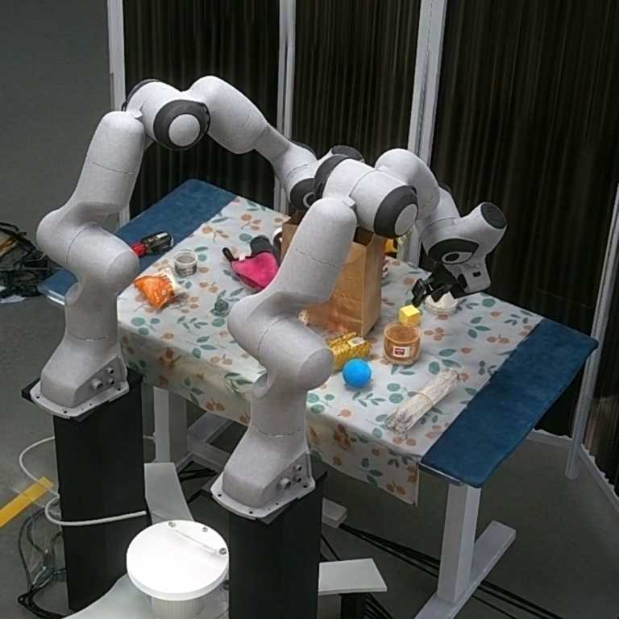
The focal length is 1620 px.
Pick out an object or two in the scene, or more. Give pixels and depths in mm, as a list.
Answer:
- black bottle (155, 245): 3946 mm
- straws (415, 413): 3458 mm
- blue round toy (355, 370): 3540 mm

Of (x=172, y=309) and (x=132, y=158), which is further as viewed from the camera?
(x=172, y=309)

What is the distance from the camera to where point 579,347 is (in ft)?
12.202

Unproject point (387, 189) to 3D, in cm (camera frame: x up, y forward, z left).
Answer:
(22.7, 305.5, -14.6)

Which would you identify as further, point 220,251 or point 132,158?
point 220,251

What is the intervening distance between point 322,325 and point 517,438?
21.78 inches

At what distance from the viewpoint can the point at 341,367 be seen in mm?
3626

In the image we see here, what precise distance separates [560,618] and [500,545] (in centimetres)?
26.4

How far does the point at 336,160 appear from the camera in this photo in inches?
122.57

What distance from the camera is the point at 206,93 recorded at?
3.304m

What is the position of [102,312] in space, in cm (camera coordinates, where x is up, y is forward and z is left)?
(-0.6, 340.1, 43.3)

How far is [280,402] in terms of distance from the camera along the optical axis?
3.151m

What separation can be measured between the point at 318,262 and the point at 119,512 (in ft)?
3.297

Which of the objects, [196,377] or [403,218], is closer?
[403,218]

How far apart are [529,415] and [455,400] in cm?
16.2

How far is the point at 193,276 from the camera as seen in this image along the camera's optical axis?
3892 mm

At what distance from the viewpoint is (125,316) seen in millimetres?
3759

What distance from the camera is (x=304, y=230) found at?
3.040 meters
